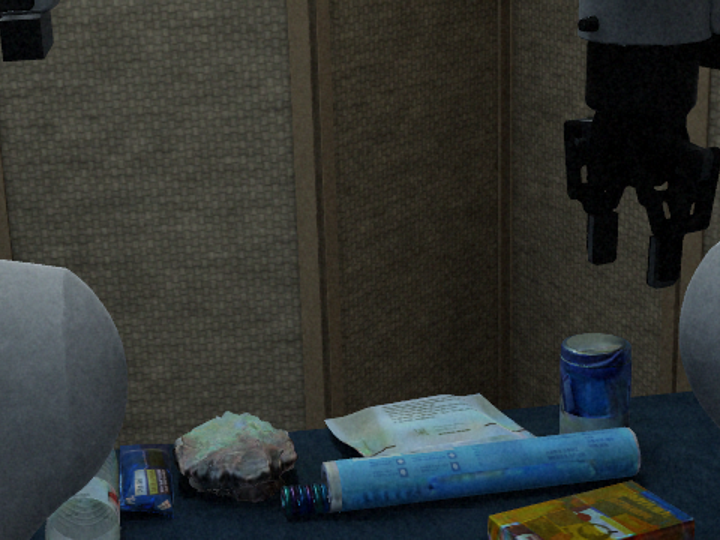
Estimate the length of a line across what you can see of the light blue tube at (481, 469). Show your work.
Real span ≈ 4.7 cm
Endpoints: (478, 444), (484, 494)
Apparent span = √((484 - 478)² + (494 - 444)²) = 50 px
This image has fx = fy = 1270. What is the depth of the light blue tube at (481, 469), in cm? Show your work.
Distance = focal length × real span / apparent span = 1270 × 4.7 / 50 = 119.4 cm
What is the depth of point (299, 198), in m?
1.762
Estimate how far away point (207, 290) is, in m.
1.807
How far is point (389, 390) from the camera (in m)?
1.967
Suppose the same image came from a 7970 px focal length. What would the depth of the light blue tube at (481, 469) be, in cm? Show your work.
Distance = focal length × real span / apparent span = 7970 × 4.7 / 50 = 749.2 cm
